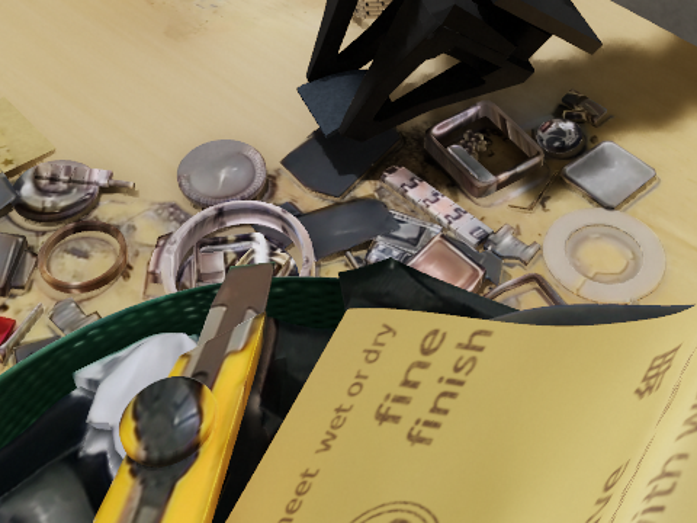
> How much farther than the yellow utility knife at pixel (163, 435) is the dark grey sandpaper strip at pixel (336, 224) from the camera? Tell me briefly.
Something like 15.2 cm.
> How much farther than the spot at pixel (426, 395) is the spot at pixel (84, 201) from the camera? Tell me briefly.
Something like 16.4 cm.
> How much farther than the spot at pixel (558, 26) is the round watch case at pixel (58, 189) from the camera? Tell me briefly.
Something like 7.7 cm.
